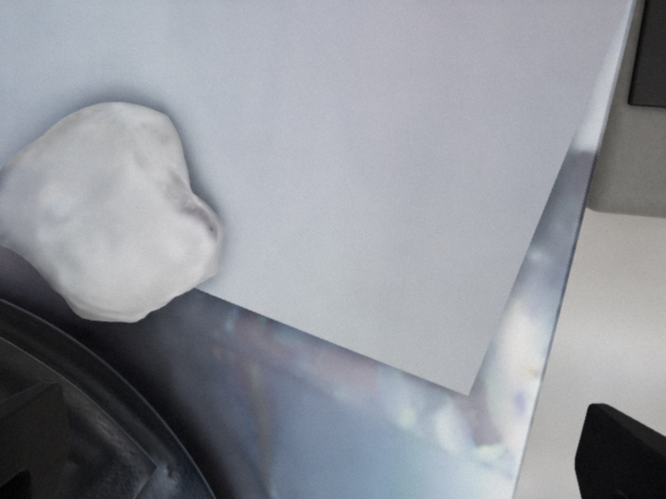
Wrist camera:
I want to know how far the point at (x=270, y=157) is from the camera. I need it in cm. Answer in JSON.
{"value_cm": 27.9}
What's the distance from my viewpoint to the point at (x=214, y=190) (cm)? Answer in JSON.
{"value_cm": 28.7}
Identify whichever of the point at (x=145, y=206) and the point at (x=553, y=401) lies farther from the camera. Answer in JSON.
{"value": "point at (x=553, y=401)"}
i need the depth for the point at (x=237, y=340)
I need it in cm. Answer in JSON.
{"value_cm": 31.1}
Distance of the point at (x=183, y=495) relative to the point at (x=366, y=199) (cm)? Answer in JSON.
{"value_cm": 15.0}
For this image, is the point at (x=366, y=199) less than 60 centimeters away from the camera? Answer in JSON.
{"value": true}
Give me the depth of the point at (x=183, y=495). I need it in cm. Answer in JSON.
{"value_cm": 28.8}
